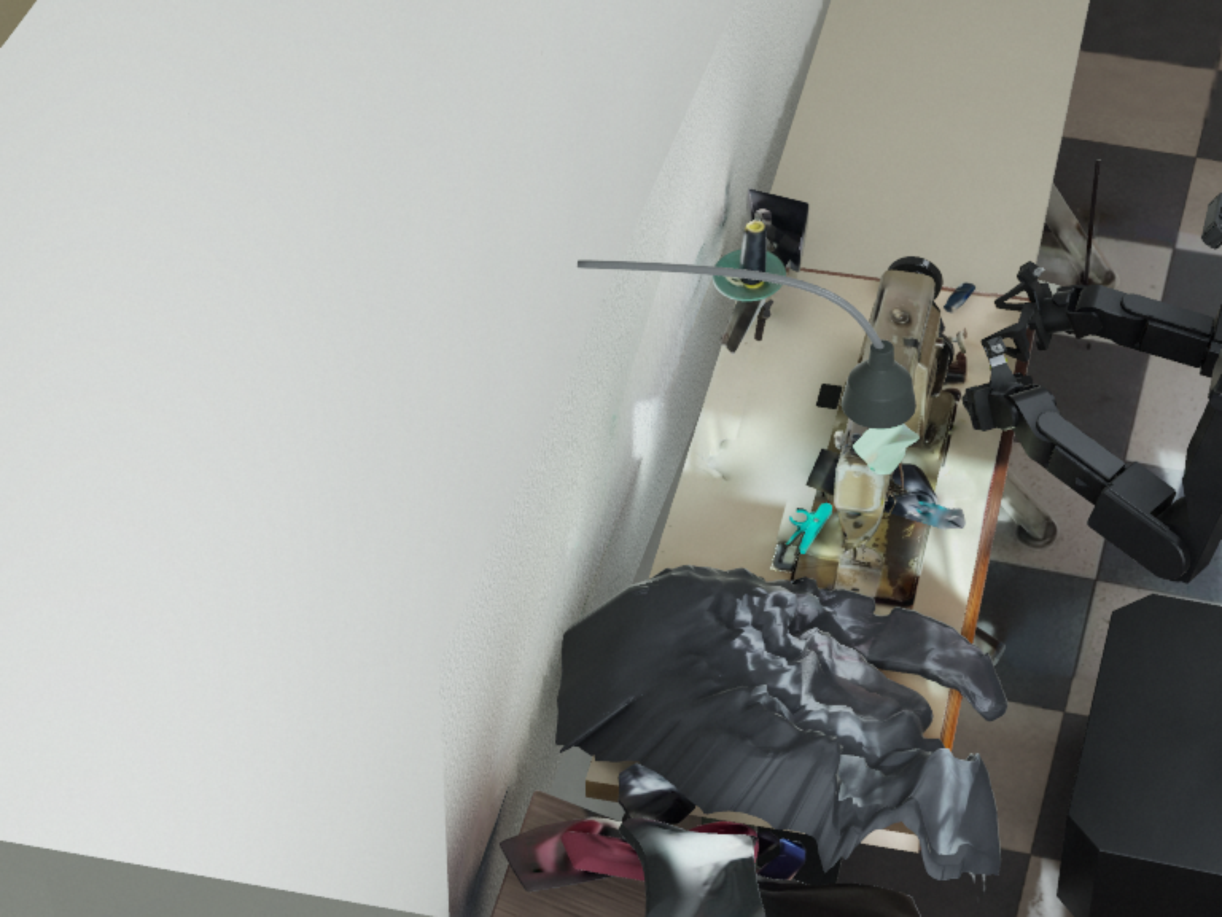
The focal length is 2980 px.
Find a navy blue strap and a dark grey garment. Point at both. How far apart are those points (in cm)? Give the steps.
Navy blue strap: pixel (793, 863), depth ≈ 405.5 cm
Dark grey garment: pixel (836, 749), depth ≈ 409.7 cm
Difference in the image plane ≈ 16.4 cm
Depth difference = 409.7 - 405.5 = 4.2 cm
Total distance = √(difference in the image plane² + depth difference²) = √(16.4² + 4.2²) = 16.9 cm
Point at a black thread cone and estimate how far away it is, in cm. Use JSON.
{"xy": [758, 260], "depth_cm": 482.5}
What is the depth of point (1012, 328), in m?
4.771
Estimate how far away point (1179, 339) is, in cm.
473.4
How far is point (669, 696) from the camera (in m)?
4.193
